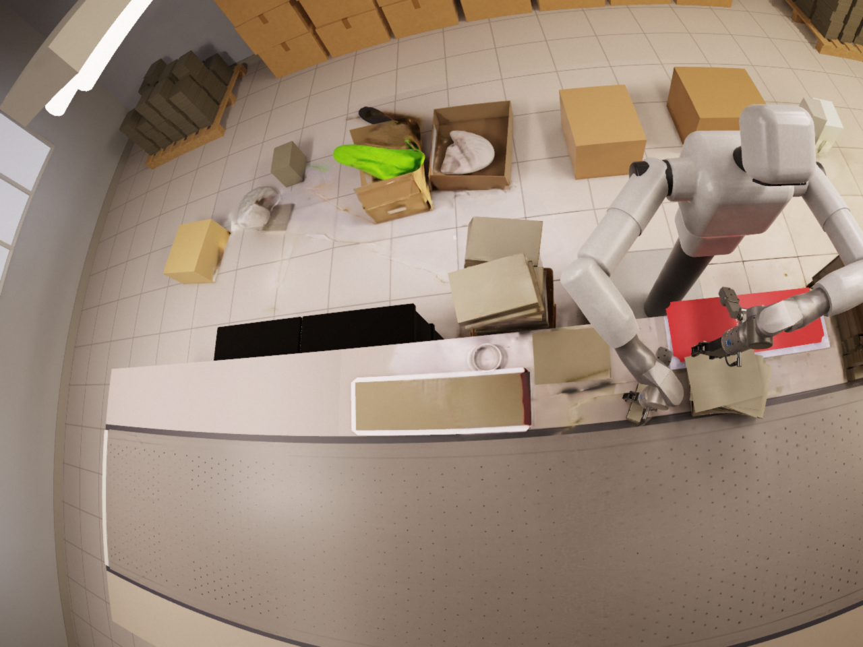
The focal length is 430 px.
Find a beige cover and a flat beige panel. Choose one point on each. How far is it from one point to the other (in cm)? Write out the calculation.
Beige cover: at (449, 410), depth ≈ 126.2 cm
Flat beige panel: at (584, 348), depth ≈ 120.4 cm
Difference across the image ≈ 44.1 cm
Depth difference = 126.2 − 120.4 = 5.8 cm
Total distance = √(difference across the image² + depth difference²) = √(44.1² + 5.8²) = 44.5 cm
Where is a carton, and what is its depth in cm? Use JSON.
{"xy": [590, 114], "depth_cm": 200.0}
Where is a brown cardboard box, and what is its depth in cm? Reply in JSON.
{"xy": [410, 199], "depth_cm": 237.0}
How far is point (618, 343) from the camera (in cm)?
81.1
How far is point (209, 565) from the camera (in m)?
1.337
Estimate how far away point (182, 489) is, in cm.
146.6
